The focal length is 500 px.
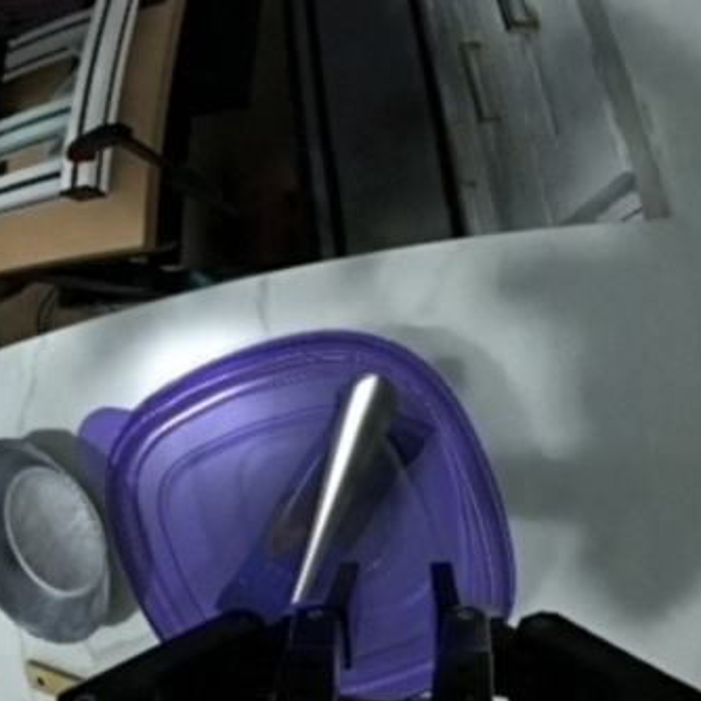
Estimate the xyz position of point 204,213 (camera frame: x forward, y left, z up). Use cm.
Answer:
(121.4, 37.5, 35.3)

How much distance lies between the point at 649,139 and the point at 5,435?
1.421 feet

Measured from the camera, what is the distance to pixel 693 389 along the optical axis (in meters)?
0.224

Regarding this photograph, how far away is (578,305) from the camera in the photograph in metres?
0.233

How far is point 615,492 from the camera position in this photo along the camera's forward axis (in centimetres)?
23.0

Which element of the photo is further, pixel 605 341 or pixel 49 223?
pixel 49 223

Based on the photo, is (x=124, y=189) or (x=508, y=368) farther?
(x=124, y=189)

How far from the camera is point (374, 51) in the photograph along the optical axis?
1.156 meters

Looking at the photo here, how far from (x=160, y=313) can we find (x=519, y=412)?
19.6 cm

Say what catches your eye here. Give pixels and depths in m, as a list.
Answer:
- silver fork (353, 416): 0.187 m
- round metal dish (22, 521): 0.274 m

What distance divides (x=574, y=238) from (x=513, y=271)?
3.8 cm

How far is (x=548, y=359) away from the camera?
0.235 m

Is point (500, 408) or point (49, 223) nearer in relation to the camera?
point (500, 408)

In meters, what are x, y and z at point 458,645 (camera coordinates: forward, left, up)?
(0.096, -0.023, -0.066)

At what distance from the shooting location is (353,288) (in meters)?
0.247

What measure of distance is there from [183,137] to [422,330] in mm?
1070

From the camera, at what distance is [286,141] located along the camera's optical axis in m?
1.188

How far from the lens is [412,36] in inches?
45.03
